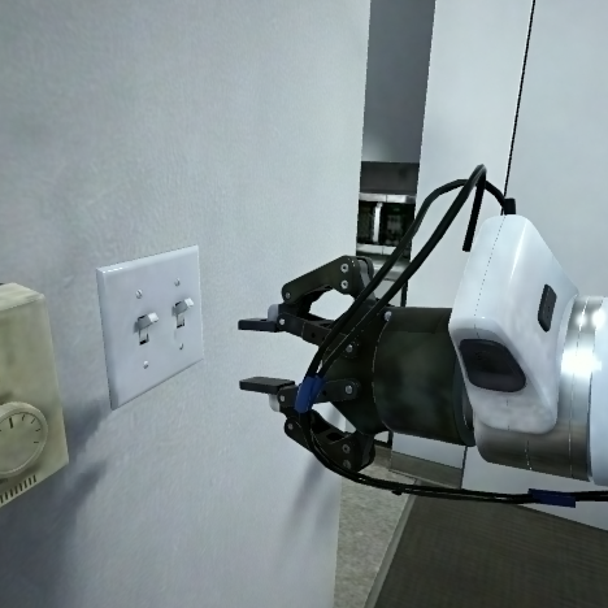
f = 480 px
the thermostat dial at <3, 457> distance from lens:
24.9 cm.
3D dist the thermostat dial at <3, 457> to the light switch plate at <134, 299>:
15.4 cm.
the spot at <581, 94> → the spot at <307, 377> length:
172.0 cm.
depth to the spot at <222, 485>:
55.2 cm.
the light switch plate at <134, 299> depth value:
37.7 cm.
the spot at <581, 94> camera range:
153.9 cm.
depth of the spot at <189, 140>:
41.5 cm.
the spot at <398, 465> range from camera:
216.8 cm.
